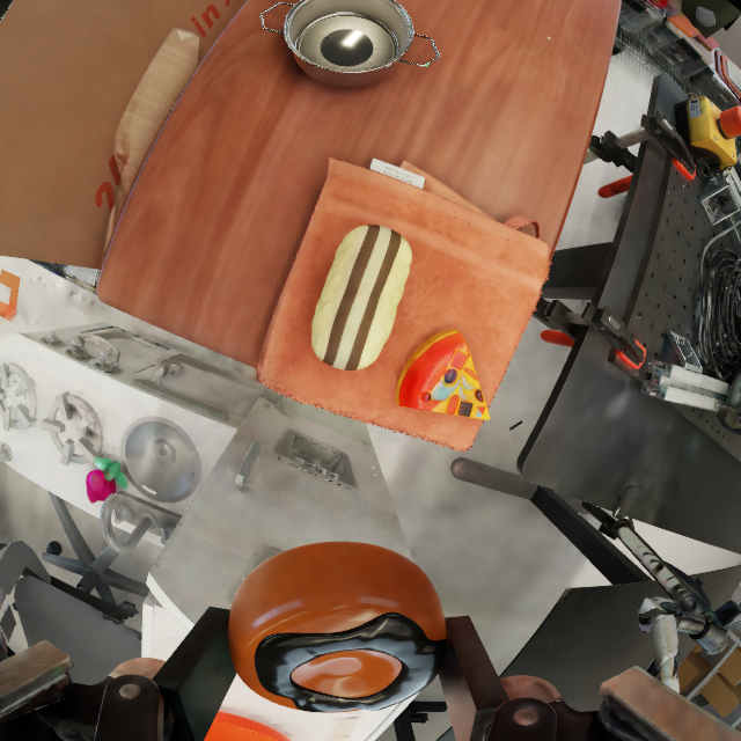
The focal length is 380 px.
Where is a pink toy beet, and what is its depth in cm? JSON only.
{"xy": [103, 483], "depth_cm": 54.2}
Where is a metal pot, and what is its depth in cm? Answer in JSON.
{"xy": [347, 46], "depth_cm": 23.4}
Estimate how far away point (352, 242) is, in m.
0.20
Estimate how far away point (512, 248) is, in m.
0.25
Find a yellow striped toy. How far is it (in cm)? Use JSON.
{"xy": [361, 308], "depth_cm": 20.4}
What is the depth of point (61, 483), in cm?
56.3
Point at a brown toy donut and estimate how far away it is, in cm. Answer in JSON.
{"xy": [381, 607], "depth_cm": 7.2}
